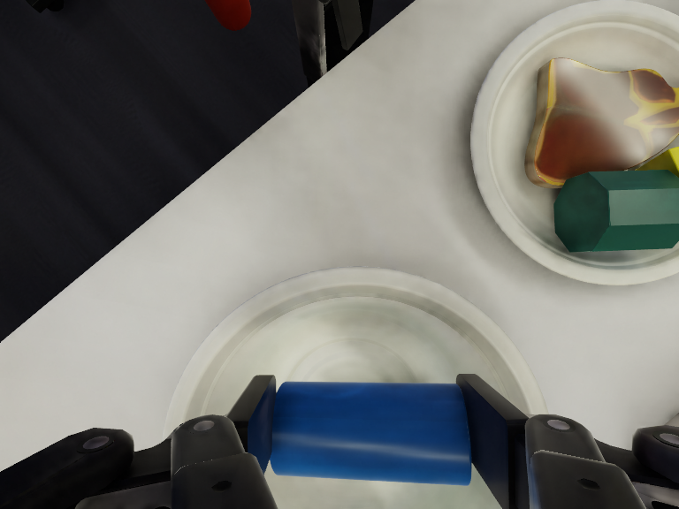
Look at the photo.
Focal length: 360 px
### Determine whether the dark green block located at (608, 212) is located at a distance greater than 60 mm from the camera. Write 1 for yes and 0 for no.
1

### Determine whether point (497, 64) is located at a distance greater than 460 mm from the camera. Write 1 for yes and 0 for no.
0

### Determine whether point (312, 455) is located at a distance greater than 200 mm from the camera. Write 1 for yes and 0 for no.
0

### Determine whether the long blue block located at (307, 421) is located at a distance greater than 60 mm from the camera. Write 1 for yes and 0 for no.
1

### Determine whether point (492, 467) is located at a distance greater than 60 mm from the camera. Write 1 for yes and 0 for no.
1

### Determine whether point (407, 214) is located at a distance greater than 100 mm from the camera. Write 1 for yes and 0 for no.
1

